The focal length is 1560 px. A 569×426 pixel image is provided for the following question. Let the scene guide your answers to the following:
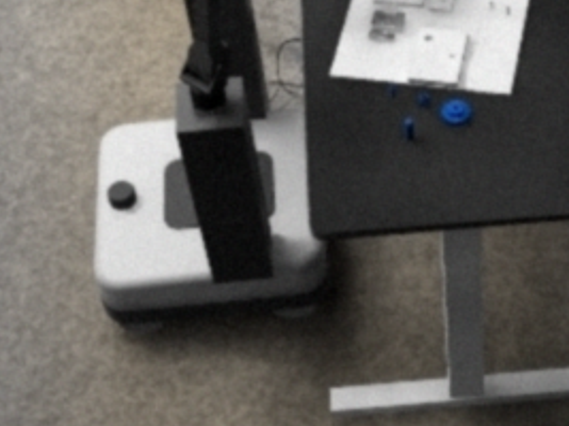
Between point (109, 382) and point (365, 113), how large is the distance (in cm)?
103.0

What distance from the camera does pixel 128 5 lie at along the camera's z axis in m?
4.609

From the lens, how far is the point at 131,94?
4.389 m

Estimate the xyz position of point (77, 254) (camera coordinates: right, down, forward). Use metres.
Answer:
(-0.527, 0.106, 4.063)

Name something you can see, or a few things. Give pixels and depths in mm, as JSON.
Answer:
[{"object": "white task board", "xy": [418, 33], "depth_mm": 3326}]

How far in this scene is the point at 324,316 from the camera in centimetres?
386.0

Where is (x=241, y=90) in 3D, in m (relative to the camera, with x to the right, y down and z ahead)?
(-0.089, -0.258, 3.306)

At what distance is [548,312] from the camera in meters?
3.794

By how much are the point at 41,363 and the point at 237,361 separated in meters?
0.480

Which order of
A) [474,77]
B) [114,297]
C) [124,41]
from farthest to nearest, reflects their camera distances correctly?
[124,41], [114,297], [474,77]

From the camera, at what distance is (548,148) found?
3119 mm

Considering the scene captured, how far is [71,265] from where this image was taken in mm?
4044

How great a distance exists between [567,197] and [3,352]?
1.558 m

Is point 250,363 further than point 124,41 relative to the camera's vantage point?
No

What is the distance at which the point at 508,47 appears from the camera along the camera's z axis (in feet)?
10.797

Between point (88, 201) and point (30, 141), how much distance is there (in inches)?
11.09

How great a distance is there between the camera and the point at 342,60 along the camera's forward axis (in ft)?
10.886
